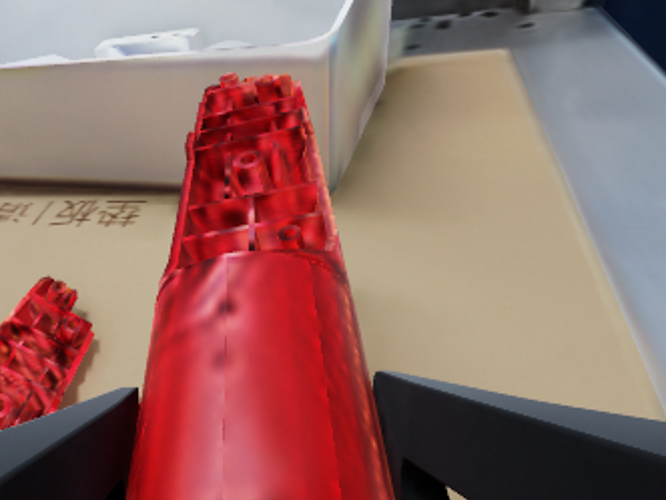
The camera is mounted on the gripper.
> Checking: how far is pixel (404, 79) from my camera right now?
A: 8.9 in
B: 2.8 in
C: 16.0 in
D: 5.0 in
C: 16.0 in
> Depth comparison between pixel (13, 171) and pixel (508, 95): which is farther?
A: pixel (508, 95)
B: pixel (13, 171)
A: pixel (508, 95)
> Which one is deeper in the image, pixel (167, 458) or pixel (5, 356)?
A: pixel (5, 356)
B: pixel (167, 458)
A: pixel (5, 356)
> Find which of pixel (311, 83) and pixel (442, 153) lies farther from the camera.
A: pixel (311, 83)
B: pixel (442, 153)
B: pixel (442, 153)
> how far is it pixel (311, 83) to pixel (5, 356)
A: 11.1 in
B: 6.2 in
C: 20.1 in
B: 6.2 in
> What's the distance between pixel (442, 153) and pixel (13, 171)?
A: 21.3 in
B: 31.8 in
C: 14.3 in
D: 9.5 in
D: 9.5 in
